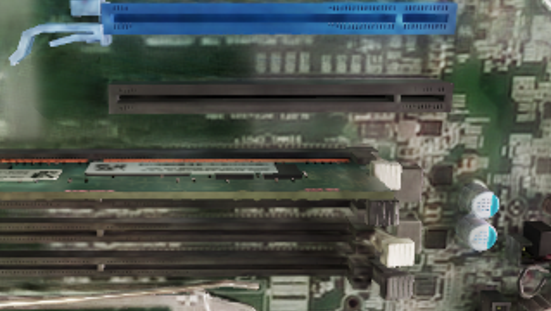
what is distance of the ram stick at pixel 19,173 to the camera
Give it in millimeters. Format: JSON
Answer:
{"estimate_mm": 149}
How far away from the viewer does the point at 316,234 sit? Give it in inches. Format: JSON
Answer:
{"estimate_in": 7.1}
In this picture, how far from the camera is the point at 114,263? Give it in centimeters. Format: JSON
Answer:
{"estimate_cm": 17.4}
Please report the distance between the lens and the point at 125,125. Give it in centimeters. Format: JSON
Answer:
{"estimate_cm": 17.0}
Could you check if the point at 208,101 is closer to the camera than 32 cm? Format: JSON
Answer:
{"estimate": true}
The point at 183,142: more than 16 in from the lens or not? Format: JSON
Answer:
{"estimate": false}
